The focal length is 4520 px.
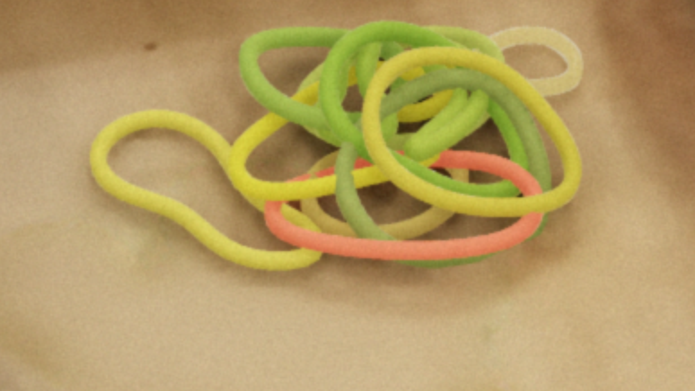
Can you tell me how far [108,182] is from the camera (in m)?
0.716

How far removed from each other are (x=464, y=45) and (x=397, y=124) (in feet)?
0.093

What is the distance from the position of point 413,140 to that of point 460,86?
0.053ft

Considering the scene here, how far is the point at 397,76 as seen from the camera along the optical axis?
721 millimetres

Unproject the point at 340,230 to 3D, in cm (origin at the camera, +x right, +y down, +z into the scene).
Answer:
(-0.1, 0.5, 70.6)

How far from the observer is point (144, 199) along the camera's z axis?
713mm

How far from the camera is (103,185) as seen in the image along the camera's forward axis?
0.717 meters

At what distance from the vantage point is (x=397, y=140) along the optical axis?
72.3 centimetres

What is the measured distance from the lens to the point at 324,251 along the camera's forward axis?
0.701 metres

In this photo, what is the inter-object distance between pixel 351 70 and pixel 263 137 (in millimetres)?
21

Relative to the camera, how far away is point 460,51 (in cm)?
72.4

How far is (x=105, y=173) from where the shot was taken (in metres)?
0.717

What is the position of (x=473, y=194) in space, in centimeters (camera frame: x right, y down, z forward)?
(2.0, 0.0, 71.1)

